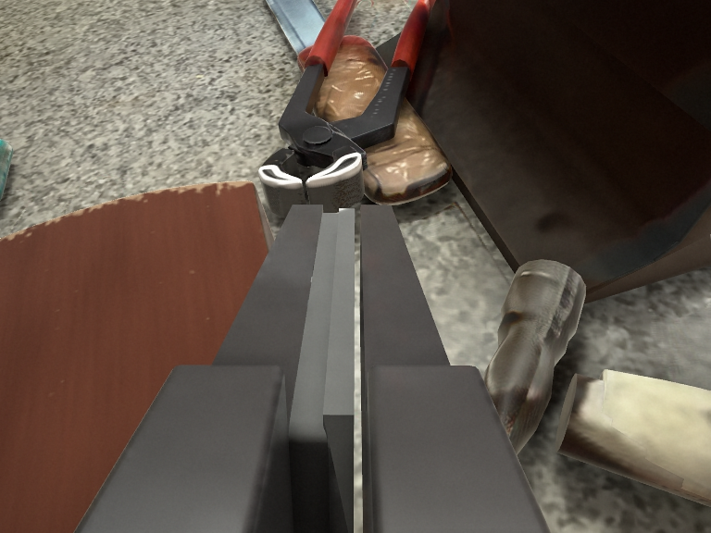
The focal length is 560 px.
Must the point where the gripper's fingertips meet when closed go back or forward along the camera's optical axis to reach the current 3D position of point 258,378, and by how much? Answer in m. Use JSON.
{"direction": "back", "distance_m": 0.045}

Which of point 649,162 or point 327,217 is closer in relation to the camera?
point 327,217

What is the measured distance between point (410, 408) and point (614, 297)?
0.194 m

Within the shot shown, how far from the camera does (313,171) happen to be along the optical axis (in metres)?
0.263

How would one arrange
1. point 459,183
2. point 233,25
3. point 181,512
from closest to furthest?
point 181,512 → point 459,183 → point 233,25

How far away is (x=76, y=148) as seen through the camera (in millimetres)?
291

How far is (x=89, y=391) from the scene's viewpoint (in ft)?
0.379

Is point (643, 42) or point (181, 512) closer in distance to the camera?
point (181, 512)

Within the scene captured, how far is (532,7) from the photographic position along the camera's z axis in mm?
225

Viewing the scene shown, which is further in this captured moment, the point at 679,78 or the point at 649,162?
the point at 649,162

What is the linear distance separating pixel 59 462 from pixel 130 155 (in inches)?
8.21

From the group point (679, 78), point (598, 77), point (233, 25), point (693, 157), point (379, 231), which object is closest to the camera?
point (379, 231)

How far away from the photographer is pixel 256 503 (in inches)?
0.97

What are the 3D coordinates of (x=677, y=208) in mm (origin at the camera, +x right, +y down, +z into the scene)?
(102, -18, 177)

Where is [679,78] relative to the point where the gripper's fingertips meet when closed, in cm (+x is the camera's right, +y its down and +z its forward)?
(7.9, -4.4, 5.7)

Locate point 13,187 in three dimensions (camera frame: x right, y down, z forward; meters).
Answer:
(-0.167, -0.039, 0.274)

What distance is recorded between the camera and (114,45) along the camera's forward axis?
0.365 metres

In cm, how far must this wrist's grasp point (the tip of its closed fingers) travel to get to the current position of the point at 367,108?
19.2

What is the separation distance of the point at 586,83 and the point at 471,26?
9.8cm

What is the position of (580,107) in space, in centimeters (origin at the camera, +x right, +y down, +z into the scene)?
(8.5, -6.0, 21.2)

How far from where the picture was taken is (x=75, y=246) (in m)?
0.144

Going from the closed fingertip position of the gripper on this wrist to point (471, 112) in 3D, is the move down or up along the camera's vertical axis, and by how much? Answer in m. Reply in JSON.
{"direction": "up", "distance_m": 0.071}

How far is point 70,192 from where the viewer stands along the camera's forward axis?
26.7 centimetres

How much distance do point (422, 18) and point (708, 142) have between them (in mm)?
186

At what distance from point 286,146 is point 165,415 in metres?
0.258

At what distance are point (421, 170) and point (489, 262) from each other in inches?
1.93

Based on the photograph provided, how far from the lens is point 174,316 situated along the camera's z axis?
127 millimetres
